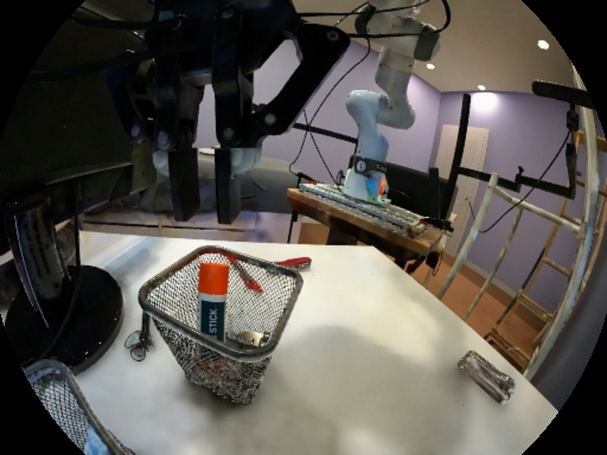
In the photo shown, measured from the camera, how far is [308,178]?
93.2 cm

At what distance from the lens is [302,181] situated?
5.718 ft

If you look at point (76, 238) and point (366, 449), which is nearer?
point (366, 449)

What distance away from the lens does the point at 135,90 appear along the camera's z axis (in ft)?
0.274

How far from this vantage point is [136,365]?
139mm

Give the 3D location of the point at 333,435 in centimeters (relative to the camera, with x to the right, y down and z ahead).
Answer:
(2.6, 18.1, 12.6)

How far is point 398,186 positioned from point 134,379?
105.1 cm

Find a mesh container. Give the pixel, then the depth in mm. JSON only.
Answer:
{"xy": [229, 351], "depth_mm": 91}

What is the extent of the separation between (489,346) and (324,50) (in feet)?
1.445

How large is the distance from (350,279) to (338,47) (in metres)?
0.377

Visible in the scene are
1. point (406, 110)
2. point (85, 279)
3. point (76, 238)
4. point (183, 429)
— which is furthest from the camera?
point (406, 110)

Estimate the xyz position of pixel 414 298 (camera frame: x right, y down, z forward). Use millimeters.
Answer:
(210, 134, 361)

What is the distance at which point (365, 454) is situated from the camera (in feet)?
0.348

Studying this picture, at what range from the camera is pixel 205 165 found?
4.789ft

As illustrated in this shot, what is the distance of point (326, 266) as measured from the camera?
1.405 feet

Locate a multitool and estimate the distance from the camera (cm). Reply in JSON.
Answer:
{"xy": [474, 366], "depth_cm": 17.7}

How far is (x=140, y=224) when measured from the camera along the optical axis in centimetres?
138.8

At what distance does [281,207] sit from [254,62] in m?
1.672

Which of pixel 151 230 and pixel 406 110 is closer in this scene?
pixel 406 110
